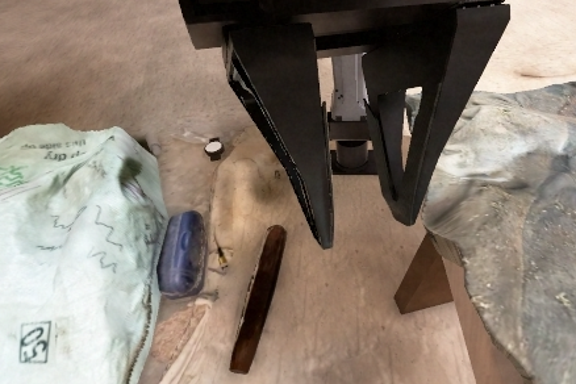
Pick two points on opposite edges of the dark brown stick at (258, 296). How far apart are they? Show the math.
Real size ~ 22.2 cm
Endpoints: (240, 373), (277, 224)
Apparent size = sqrt((277 - 240)**2 + (373 - 224)**2) = 154 px
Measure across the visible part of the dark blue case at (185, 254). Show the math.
Real size ~ 7.1 cm
Endpoints: (160, 252), (206, 257)
Apparent size = sqrt((206 - 160)**2 + (257 - 252)**2) = 46 px
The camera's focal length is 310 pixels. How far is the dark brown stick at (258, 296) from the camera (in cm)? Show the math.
Distance = focal length * real size / apparent size = 310 * 22.2 / 154 = 44.7 cm
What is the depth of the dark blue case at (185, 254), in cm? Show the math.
Distance = focal length * real size / apparent size = 310 * 7.1 / 46 = 47.8 cm
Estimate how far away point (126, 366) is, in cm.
39.4
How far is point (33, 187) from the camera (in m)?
0.486
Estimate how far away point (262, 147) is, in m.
0.684
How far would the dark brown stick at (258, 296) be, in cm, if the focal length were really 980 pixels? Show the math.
Distance = focal length * real size / apparent size = 980 * 22.2 / 154 = 141.3 cm
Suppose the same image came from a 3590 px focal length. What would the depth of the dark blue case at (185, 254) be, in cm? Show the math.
Distance = focal length * real size / apparent size = 3590 * 7.1 / 46 = 554.1 cm
